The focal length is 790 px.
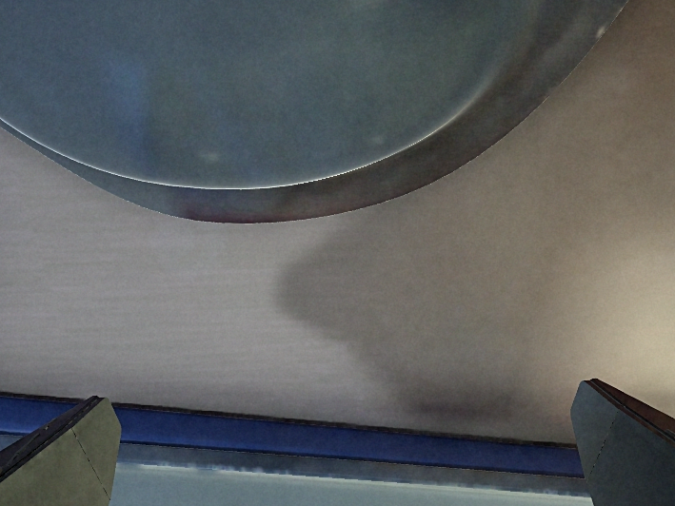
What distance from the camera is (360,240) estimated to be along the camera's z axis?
18.5cm

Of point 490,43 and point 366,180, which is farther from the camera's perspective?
point 366,180

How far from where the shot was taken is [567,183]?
0.176m

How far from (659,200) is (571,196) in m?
0.020

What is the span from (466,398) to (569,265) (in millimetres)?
51

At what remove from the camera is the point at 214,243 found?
184mm

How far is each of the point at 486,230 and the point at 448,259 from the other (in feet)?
0.038

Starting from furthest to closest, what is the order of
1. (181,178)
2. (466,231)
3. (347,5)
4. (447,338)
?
(447,338) > (466,231) > (181,178) > (347,5)

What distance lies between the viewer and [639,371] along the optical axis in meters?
0.215

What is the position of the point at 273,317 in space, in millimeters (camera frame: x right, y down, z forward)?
(-16, 16, 199)

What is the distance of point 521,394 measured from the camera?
0.219m

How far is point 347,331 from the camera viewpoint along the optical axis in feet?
0.664

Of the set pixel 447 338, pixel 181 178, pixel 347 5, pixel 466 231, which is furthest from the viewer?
pixel 447 338

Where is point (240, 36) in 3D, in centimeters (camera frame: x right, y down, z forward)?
(-1.7, -3.7, 13.5)

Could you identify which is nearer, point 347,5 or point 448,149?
point 347,5

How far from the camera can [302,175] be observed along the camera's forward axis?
15.6cm

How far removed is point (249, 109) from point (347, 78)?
0.019 meters

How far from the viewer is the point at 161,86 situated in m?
0.139

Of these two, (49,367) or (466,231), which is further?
(49,367)

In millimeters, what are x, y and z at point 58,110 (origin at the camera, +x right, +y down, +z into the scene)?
(-50, -26, 142)

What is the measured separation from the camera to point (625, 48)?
6.19 inches

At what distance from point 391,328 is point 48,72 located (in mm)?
104

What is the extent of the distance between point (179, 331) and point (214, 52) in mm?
87
